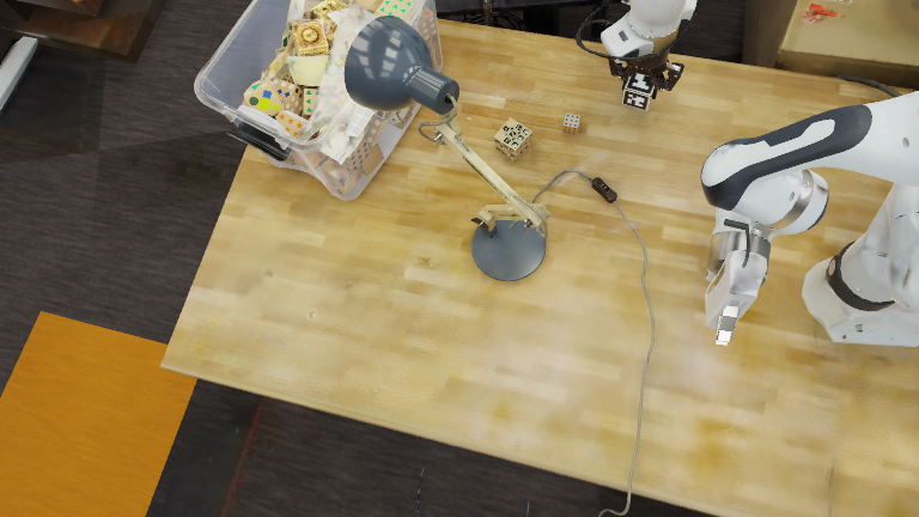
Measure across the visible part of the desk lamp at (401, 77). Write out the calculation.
Real span ≈ 13.3 cm
Opposite edges: (396, 111), (411, 26)
Span in pixels = √((411 − 396)² + (111 − 26)²) = 86 px
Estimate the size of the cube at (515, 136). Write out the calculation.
Real span ≈ 7.1 cm
Opposite edges: (502, 152), (525, 126)
Span in pixels = √((525 − 502)² + (152 − 126)²) = 35 px
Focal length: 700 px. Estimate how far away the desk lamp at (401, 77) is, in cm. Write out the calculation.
Depth = focal length × real span / span in pixels = 700 × 13.3 / 86 = 108.3 cm
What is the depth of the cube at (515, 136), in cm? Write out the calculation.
Depth = focal length × real span / span in pixels = 700 × 7.1 / 35 = 142.0 cm
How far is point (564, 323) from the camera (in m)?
1.339
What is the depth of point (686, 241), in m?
1.367
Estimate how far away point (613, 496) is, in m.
1.908
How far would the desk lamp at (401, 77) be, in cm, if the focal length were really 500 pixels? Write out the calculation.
Depth = focal length × real span / span in pixels = 500 × 13.3 / 86 = 77.3 cm
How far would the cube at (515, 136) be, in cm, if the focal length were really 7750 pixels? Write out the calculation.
Depth = focal length × real span / span in pixels = 7750 × 7.1 / 35 = 1572.1 cm
